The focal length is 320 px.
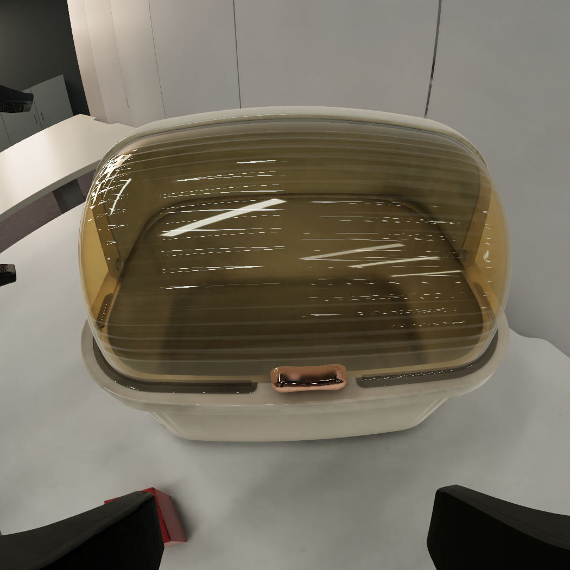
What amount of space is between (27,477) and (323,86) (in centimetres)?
68.1

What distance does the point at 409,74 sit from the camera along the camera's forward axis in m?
0.343

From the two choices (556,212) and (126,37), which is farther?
(126,37)

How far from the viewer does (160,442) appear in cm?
28.3

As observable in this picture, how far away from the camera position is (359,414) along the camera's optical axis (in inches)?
9.20

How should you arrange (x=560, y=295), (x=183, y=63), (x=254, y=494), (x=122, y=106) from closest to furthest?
1. (x=254, y=494)
2. (x=560, y=295)
3. (x=183, y=63)
4. (x=122, y=106)

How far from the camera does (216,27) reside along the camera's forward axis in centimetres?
52.0

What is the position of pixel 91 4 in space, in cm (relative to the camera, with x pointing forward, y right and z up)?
(85.0, -84.3, 127.5)

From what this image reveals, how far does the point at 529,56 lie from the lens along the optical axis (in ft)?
0.716

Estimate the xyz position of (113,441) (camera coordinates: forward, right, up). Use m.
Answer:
(0.279, -0.184, -0.164)

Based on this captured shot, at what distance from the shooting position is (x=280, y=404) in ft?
0.582

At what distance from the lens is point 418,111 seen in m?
0.367

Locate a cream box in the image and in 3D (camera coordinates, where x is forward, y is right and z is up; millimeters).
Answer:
[287, 303], at (157, 1, -9)

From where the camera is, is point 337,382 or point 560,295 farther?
point 560,295

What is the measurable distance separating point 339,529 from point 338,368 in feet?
0.580

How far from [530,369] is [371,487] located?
10.70 inches

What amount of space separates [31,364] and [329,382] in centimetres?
42.0

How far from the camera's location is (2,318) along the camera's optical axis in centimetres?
40.1
